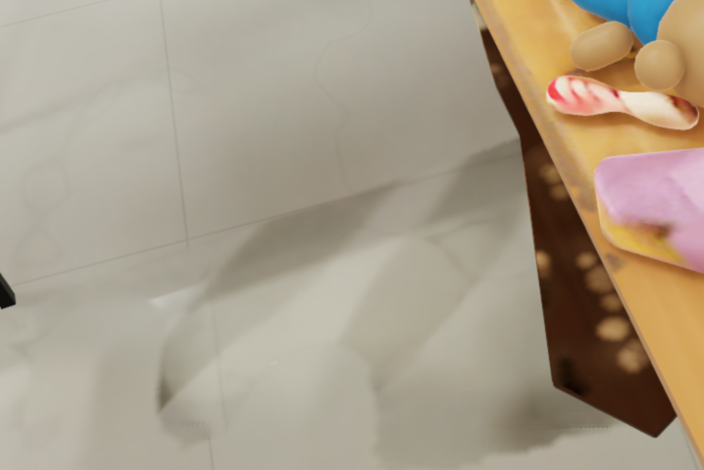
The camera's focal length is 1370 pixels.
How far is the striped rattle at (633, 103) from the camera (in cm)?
106.9
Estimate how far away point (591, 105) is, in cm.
107.0
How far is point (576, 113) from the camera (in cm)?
108.0
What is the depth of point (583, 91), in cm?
106.8
